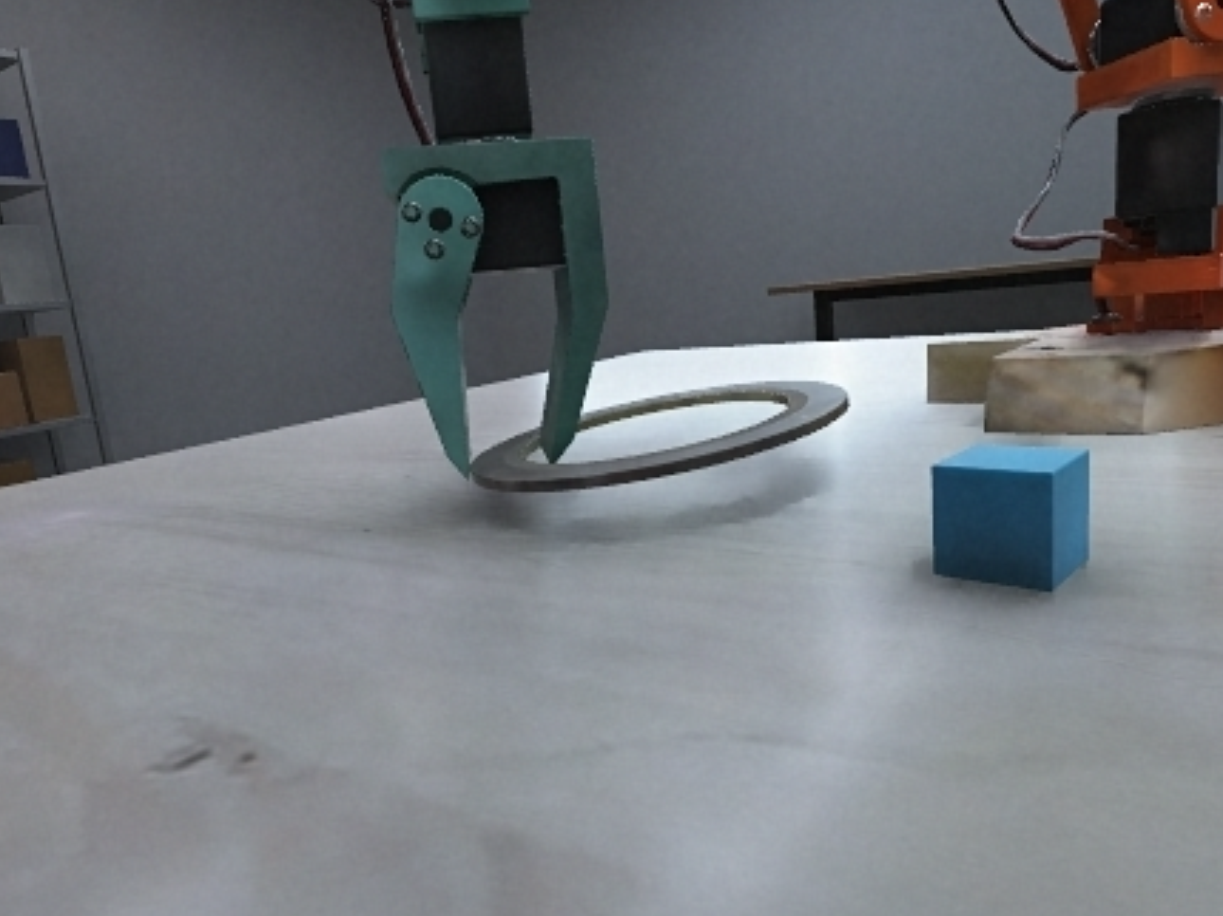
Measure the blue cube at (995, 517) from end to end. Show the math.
Physical size ≈ 2.6 cm
Endpoints: (933, 517), (1088, 517)
Apparent size = 1088 − 933 = 155 px
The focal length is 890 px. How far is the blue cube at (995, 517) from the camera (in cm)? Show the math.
Depth = focal length × physical size ÷ apparent size = 890 × 2.6 ÷ 155 = 14.9 cm
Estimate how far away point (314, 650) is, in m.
0.151
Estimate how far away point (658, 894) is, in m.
0.082
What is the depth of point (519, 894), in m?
0.083
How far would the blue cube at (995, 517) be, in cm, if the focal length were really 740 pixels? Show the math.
Depth = focal length × physical size ÷ apparent size = 740 × 2.6 ÷ 155 = 12.4 cm
